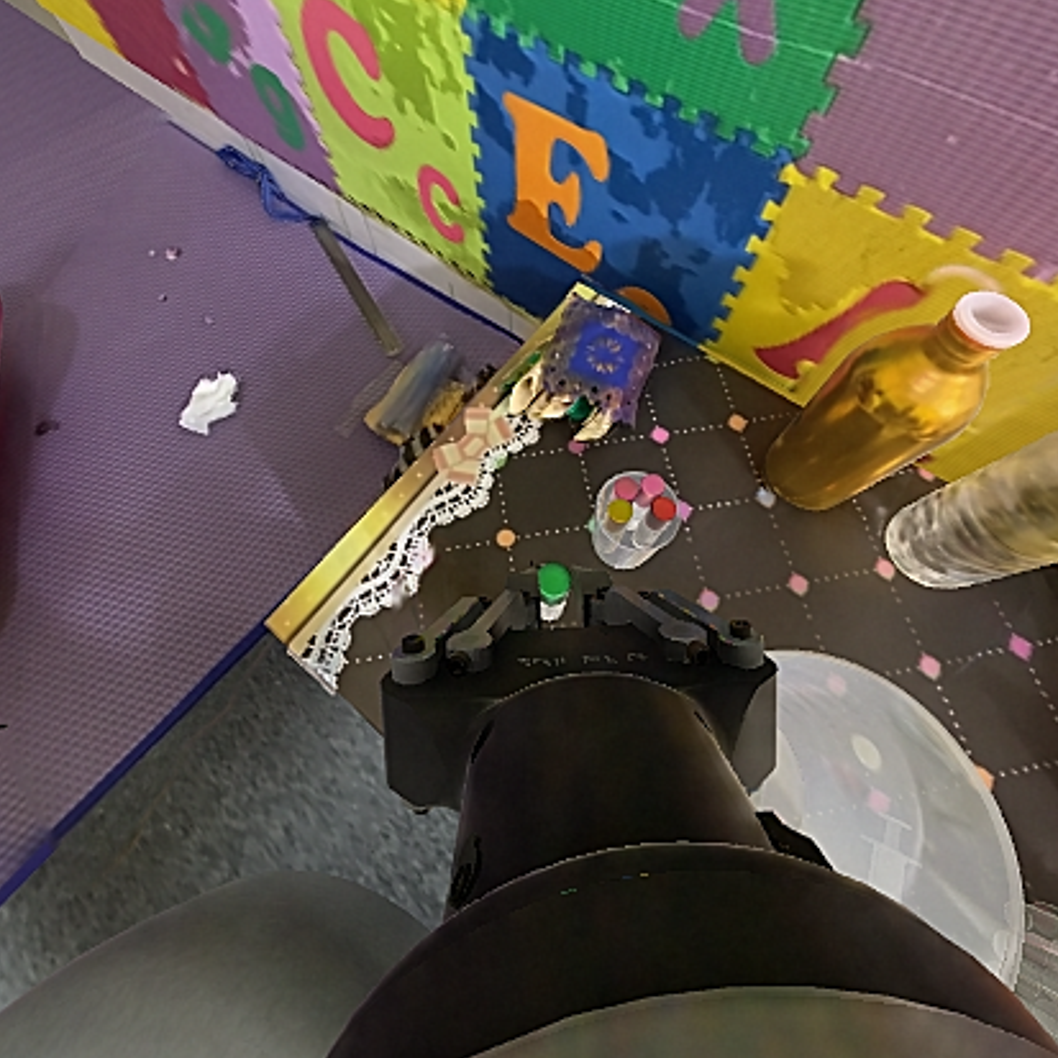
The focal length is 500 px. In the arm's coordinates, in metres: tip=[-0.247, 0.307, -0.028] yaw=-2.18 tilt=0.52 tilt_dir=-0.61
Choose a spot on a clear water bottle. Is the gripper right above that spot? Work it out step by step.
Clear water bottle: at (1020, 500)
Where the gripper would land: (552, 575)
Error right in the image ≈ 0.266 m
Error up in the image ≈ 0.034 m
Image right, in the arm's axes = (cos(yaw), sin(yaw)) = (cos(-2.18), sin(-2.18)) = (-0.572, -0.820)
Image up, in the arm's axes = (-sin(yaw), cos(yaw)) = (0.820, -0.572)
Move = error right × image right + error up × image up = 0.266 × (-0.572, -0.820) + 0.034 × (0.820, -0.572) = (-0.124, -0.238) m
Target = tip + move = (-0.247, 0.307) + (-0.124, -0.238) = (-0.371, 0.069) m
Length of the move = √((-0.124)² + (-0.238)²) = 0.268 m
Lined up (within 0.02 m)? 0.268 ≥ 0.02, so no
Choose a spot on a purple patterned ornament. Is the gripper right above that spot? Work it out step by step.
Purple patterned ornament: at (600, 344)
Where the gripper would land: (552, 575)
Error right in the image ≈ 0.059 m
Error up in the image ≈ 0.224 m
Image right, in the arm's axes = (cos(yaw), sin(yaw)) = (cos(-2.18), sin(-2.18)) = (-0.572, -0.820)
Image up, in the arm's axes = (-sin(yaw), cos(yaw)) = (0.820, -0.572)
Move = error right × image right + error up × image up = 0.059 × (-0.572, -0.820) + 0.224 × (0.820, -0.572) = (0.150, -0.177) m
Target = tip + move = (-0.247, 0.307) + (0.150, -0.177) = (-0.097, 0.130) m
Length of the move = √(0.150² + (-0.177)²) = 0.232 m
Lined up (within 0.02 m)? 0.232 ≥ 0.02, so no
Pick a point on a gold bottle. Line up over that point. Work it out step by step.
Gold bottle: at (849, 434)
Where the gripper would land: (552, 575)
Error right in the image ≈ 0.192 m
Error up in the image ≈ 0.087 m
Image right, in the arm's axes = (cos(yaw), sin(yaw)) = (cos(-2.18), sin(-2.18)) = (-0.572, -0.820)
Image up, in the arm's axes = (-sin(yaw), cos(yaw)) = (0.820, -0.572)
Move = error right × image right + error up × image up = 0.192 × (-0.572, -0.820) + 0.087 × (0.820, -0.572) = (-0.038, -0.207) m
Target = tip + move = (-0.247, 0.307) + (-0.038, -0.207) = (-0.285, 0.100) m
Length of the move = √((-0.038)² + (-0.207)²) = 0.210 m
Lined up before the move (within 0.02 m)? 0.210 ≥ 0.02, so no
